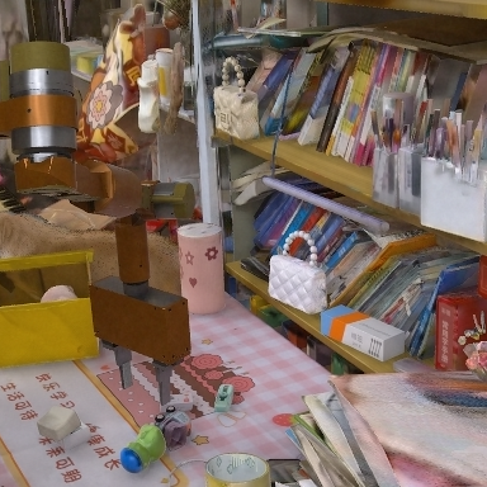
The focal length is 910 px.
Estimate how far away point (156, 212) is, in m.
1.184
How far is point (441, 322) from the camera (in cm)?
133.4
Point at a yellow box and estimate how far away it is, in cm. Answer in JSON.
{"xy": [19, 330], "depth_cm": 156.9}
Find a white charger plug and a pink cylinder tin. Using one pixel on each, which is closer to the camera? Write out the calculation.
White charger plug: pixel (79, 435), depth ≈ 133.7 cm
Pink cylinder tin: pixel (198, 296), depth ≈ 172.7 cm
Compare the depths: 133.7 < 172.7
Closer: white charger plug
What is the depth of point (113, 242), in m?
1.836
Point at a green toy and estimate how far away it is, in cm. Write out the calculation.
Location: (136, 452)
Edge pixels: (124, 469), (161, 432)
Size in the image = √((161 − 124)² + (469 − 432)²) = 52 px
Actual size ≈ 7.2 cm
Distance from the camera = focal length × actual size / size in the image = 910 × 7.2 / 52 = 126.0 cm
